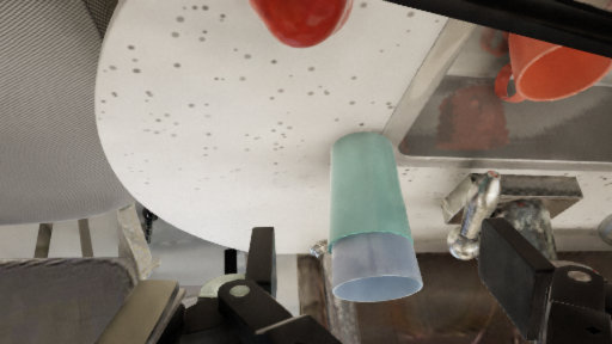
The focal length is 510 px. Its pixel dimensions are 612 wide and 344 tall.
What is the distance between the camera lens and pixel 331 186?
295 mm

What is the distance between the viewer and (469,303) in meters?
0.49

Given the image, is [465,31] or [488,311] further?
[488,311]

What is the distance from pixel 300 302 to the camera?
457 mm

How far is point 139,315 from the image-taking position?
0.10 metres

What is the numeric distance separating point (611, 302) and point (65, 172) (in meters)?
0.47

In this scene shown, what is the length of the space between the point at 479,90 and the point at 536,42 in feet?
0.22

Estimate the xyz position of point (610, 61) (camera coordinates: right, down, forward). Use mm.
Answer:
(185, -67, 307)

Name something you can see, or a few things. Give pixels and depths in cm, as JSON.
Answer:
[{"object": "blue cup", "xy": [362, 271], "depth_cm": 25.4}, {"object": "teal cup", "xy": [365, 200], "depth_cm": 27.3}, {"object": "tap lever", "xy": [465, 247], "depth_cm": 35.3}]

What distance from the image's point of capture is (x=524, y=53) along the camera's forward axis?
0.31 meters

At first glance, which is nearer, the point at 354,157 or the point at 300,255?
the point at 354,157

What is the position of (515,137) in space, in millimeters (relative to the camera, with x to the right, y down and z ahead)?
(147, -24, 356)

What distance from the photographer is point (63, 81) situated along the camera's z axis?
0.36m

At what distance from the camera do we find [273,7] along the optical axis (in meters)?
0.17

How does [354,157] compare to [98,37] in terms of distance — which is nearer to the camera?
[354,157]

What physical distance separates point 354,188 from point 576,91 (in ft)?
0.56

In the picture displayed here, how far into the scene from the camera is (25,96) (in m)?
0.38

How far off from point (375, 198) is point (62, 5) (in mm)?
223
